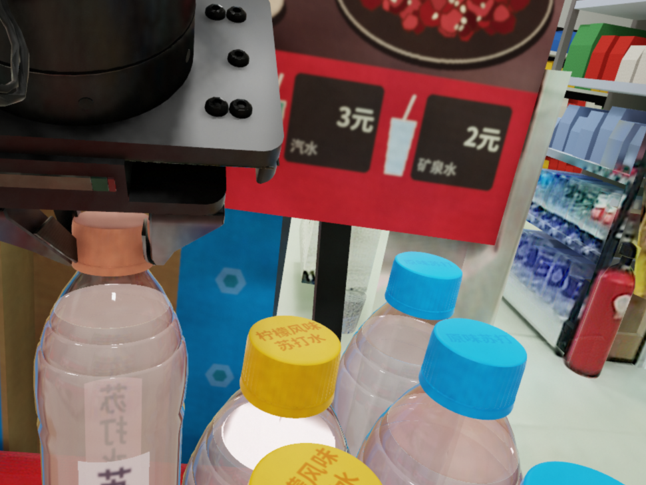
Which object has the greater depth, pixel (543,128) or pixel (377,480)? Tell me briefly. Measured from the camera, the farther of pixel (543,128) and pixel (377,480) is pixel (543,128).
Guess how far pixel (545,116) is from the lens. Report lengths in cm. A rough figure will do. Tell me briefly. Seen from the camera, pixel (545,116) lies at a depth of 25 centimeters.
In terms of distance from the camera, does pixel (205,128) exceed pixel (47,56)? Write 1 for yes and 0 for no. 1
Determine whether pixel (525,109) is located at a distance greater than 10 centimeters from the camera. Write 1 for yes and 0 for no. 1
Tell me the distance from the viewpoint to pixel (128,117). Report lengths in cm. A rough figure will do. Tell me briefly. Seen from the camera, pixel (128,117) lies at a depth of 12 centimeters.
